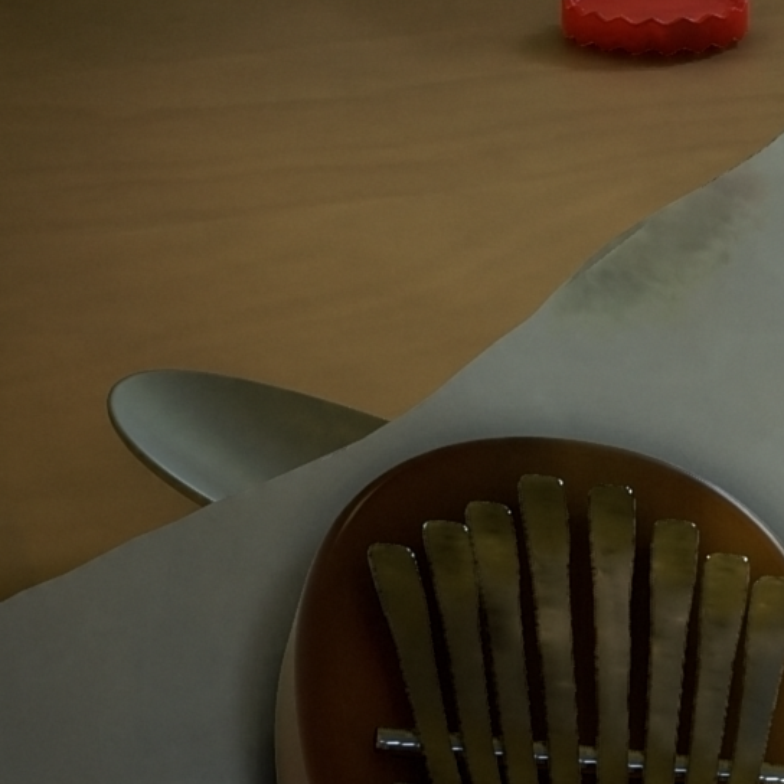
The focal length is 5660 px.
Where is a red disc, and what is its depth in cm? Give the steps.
Pixel: (699, 7)
Edges: (560, 12), (749, 12)
Span in pixels = 749 - 560 = 189 px
Actual span ≈ 3.2 cm
Distance from the camera = focal length · actual span / span in pixels = 5660 · 3.2 / 189 = 95.8 cm
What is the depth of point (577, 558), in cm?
52.7
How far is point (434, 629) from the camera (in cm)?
51.7
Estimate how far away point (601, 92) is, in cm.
92.1
